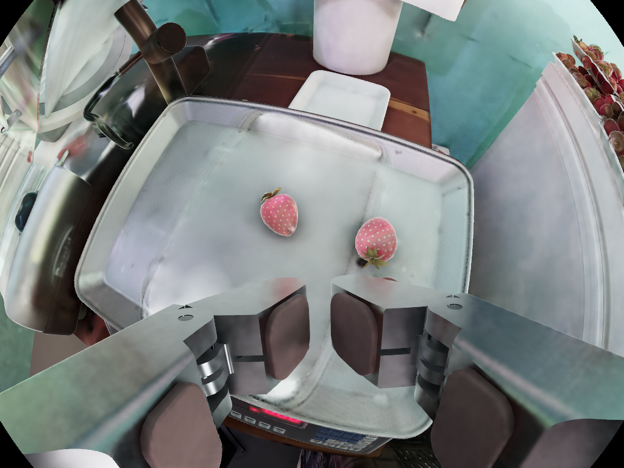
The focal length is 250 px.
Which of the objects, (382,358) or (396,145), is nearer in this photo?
(382,358)

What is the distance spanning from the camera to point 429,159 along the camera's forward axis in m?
0.21

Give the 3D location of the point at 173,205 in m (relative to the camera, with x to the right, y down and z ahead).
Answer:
(-0.125, -0.026, 0.201)

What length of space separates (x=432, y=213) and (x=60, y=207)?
414mm

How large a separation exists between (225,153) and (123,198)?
0.11 meters

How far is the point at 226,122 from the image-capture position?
230 mm

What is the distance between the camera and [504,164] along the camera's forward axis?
0.44 meters

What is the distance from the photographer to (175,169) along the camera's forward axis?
0.700 feet

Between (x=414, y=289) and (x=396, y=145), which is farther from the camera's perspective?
(x=396, y=145)

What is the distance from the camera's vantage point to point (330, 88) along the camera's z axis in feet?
1.33

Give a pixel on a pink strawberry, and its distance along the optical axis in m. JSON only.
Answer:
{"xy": [378, 237], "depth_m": 0.163}

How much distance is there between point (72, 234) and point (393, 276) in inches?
14.54

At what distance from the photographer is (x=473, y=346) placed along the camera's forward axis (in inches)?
1.68

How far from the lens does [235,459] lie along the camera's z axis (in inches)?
21.33

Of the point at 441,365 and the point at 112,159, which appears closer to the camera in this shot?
the point at 441,365

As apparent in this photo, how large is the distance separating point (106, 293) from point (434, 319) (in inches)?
9.57

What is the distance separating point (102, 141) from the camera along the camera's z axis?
0.835 feet

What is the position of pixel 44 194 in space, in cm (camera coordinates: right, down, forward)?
(-33.1, -4.9, 18.0)
